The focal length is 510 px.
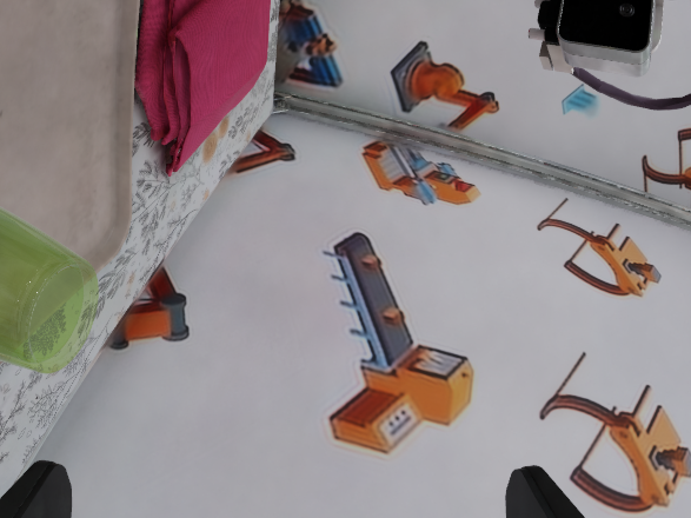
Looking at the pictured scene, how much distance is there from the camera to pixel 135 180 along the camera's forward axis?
1.429 ft

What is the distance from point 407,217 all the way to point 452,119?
22.2cm

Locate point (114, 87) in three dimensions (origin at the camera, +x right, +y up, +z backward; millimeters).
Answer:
(-177, 130, -349)

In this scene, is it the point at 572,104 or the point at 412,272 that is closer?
the point at 412,272

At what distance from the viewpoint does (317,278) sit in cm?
60.4

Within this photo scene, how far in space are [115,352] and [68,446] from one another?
0.115 metres

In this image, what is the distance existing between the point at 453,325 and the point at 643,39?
0.441 m

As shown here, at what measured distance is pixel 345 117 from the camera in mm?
816

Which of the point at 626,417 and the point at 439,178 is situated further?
the point at 439,178

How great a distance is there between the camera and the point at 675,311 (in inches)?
25.43

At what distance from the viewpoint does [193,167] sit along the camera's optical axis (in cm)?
55.7

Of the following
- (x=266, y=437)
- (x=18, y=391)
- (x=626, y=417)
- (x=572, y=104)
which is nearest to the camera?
(x=18, y=391)

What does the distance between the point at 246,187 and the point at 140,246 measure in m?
0.243

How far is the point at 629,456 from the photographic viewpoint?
0.482 meters

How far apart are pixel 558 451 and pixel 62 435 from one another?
494mm

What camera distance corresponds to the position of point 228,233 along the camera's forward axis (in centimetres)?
63.3

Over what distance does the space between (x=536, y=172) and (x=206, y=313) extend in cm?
57.5

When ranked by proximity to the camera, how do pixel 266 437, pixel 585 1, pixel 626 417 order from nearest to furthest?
pixel 585 1 → pixel 266 437 → pixel 626 417

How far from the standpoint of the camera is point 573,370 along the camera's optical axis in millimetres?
558

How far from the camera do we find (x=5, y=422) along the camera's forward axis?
32.0 centimetres

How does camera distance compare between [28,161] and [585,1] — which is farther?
[28,161]

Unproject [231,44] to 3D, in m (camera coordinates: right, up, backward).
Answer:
(-0.111, 0.209, -0.459)

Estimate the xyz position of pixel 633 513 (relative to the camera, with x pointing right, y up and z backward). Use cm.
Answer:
(30.3, -27.2, -43.4)
